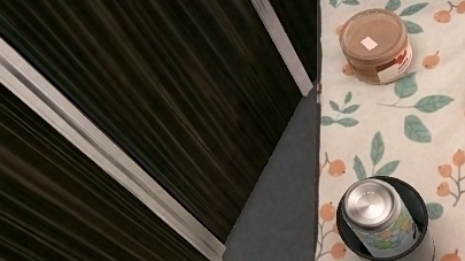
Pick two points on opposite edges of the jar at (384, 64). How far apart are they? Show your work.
Actual size ≈ 7.8 cm
Endpoints: (354, 75), (412, 55)
Size in the image = √((412 - 354)² + (75 - 55)²) = 61 px
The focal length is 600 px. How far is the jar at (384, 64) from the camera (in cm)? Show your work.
Distance from the camera = focal length × actual size / size in the image = 600 × 7.8 / 61 = 76.7 cm
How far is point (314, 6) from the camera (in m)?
1.602
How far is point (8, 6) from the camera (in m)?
0.956
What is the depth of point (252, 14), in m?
1.462
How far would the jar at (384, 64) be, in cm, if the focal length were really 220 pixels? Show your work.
Distance from the camera = focal length × actual size / size in the image = 220 × 7.8 / 61 = 28.1 cm
